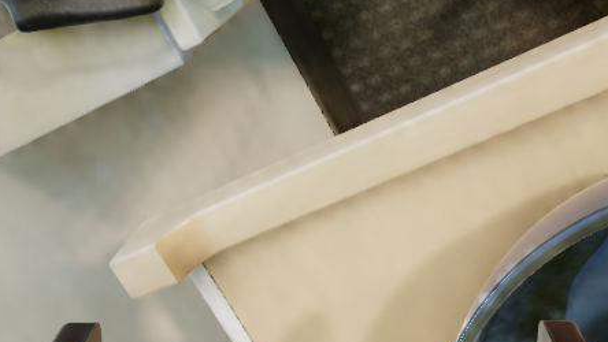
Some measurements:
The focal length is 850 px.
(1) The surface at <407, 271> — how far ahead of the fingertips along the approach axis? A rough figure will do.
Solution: approximately 13 cm
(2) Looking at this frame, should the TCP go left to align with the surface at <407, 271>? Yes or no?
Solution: no
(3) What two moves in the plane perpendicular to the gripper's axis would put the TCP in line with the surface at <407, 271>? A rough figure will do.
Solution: right 3 cm and down 4 cm
